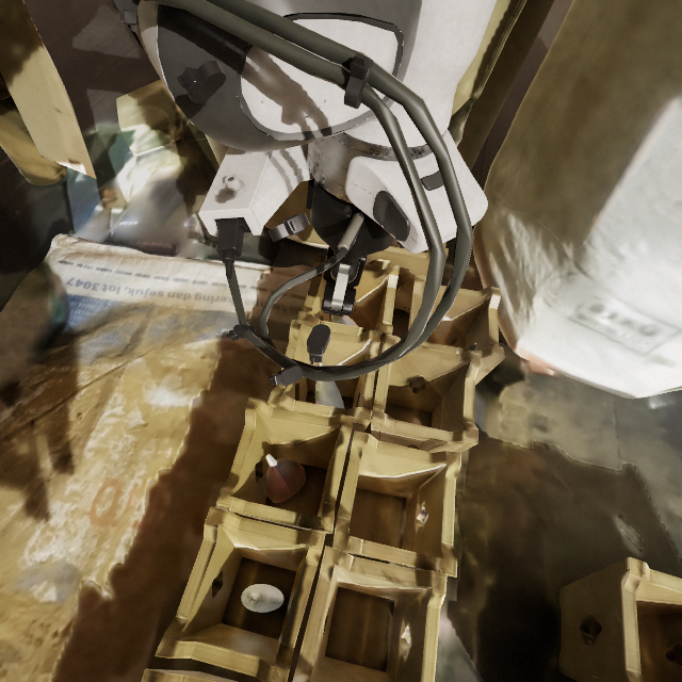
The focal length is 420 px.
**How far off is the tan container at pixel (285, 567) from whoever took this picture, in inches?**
Approximately 15.7in.

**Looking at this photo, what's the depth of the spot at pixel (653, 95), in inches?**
The camera is 10.7in from the spot at pixel (653, 95).

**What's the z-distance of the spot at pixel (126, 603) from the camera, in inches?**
About 15.5in.

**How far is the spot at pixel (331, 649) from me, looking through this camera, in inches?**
Estimated at 14.7in.

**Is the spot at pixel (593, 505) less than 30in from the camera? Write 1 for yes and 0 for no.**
1

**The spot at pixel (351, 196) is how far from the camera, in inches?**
Roughly 10.7in from the viewpoint.

